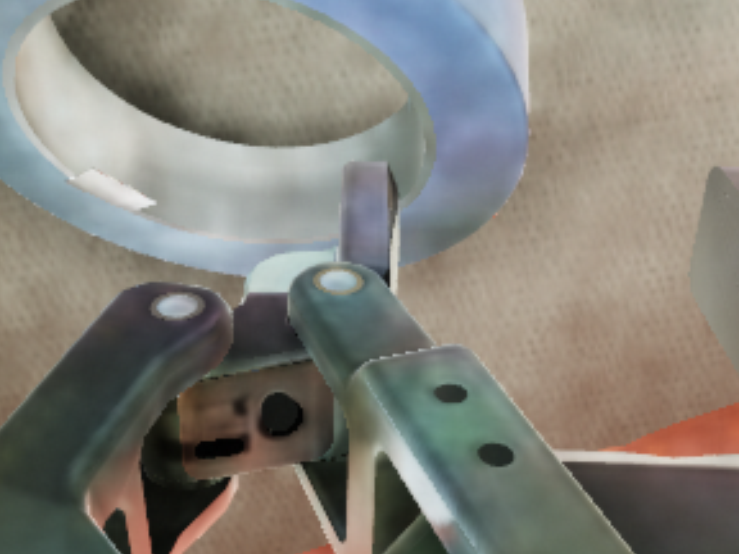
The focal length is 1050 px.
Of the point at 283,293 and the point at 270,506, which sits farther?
the point at 270,506

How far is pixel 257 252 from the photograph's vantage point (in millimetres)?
224

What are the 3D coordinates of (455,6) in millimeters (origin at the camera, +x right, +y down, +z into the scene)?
(12, -39, 153)

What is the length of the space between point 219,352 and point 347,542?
2.5 centimetres

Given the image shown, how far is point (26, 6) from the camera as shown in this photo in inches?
6.39

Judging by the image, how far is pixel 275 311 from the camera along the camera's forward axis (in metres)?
0.13

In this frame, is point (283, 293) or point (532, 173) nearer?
point (283, 293)

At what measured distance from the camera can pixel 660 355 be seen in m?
0.28

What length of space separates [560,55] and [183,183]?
0.312 feet

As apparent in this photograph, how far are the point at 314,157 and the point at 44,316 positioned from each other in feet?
0.25

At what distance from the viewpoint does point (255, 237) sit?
21.9 centimetres

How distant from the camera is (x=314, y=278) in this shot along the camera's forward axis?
0.400 feet

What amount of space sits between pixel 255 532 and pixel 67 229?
9.3 cm

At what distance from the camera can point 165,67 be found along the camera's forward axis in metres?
0.24

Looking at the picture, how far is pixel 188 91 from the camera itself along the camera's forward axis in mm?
238

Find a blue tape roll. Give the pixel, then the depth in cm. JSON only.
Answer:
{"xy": [450, 34], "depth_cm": 15.8}

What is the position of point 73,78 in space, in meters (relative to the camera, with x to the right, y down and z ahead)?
(-0.060, -0.040, 0.209)
